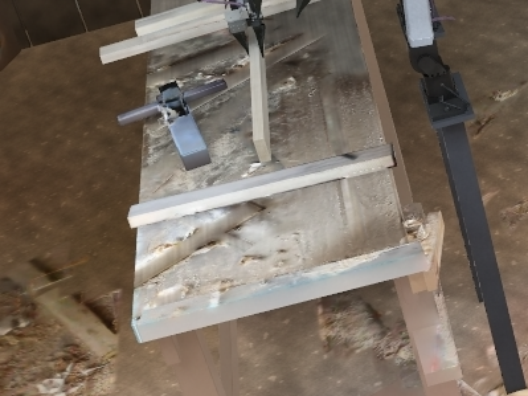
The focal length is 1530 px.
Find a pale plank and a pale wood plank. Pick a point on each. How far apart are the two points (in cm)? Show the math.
Pale plank: at (205, 196), depth: about 322.6 cm
Pale wood plank: at (257, 113), depth: about 336.5 cm
Difference across the image: about 21.1 cm
Depth difference = 336.5 - 322.6 = 13.9 cm
Straight-line distance = sqrt(difference across the image^2 + depth difference^2) = sqrt(21.1^2 + 13.9^2) = 25.3 cm
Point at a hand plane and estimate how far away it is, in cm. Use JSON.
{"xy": [188, 137], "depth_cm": 345.3}
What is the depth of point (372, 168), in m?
3.207
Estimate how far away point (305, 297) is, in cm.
288.8
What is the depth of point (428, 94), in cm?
340.9
